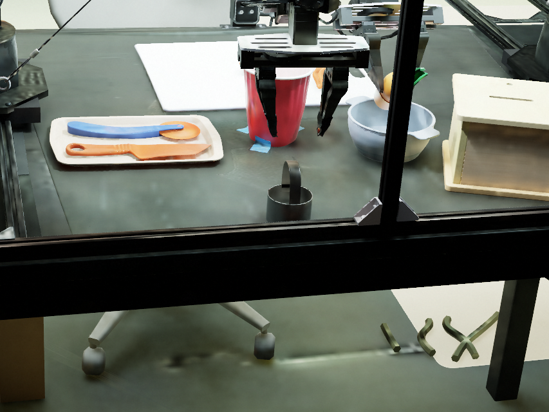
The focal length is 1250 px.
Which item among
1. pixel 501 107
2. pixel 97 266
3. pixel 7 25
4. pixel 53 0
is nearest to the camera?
pixel 97 266

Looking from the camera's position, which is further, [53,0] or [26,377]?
[53,0]

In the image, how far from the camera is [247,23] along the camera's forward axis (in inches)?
84.50

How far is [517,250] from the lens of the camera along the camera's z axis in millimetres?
1606

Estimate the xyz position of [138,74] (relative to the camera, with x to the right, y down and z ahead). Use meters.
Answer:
(-0.209, -0.201, 1.928)

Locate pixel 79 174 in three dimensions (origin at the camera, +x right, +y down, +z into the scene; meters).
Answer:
(-0.250, -0.041, 1.611)

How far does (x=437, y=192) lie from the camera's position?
1.635 metres

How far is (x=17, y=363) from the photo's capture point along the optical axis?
2381mm

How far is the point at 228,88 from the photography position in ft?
6.203

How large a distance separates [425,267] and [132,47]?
70.0 centimetres

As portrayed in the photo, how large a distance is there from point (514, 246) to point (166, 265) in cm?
44.1

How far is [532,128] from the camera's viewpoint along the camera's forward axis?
5.238ft

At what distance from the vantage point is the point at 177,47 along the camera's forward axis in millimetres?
2036

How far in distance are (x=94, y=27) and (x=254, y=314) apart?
69.2cm

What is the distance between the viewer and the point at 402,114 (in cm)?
145.2

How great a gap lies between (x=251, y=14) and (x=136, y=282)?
79.0 cm

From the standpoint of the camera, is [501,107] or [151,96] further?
[151,96]
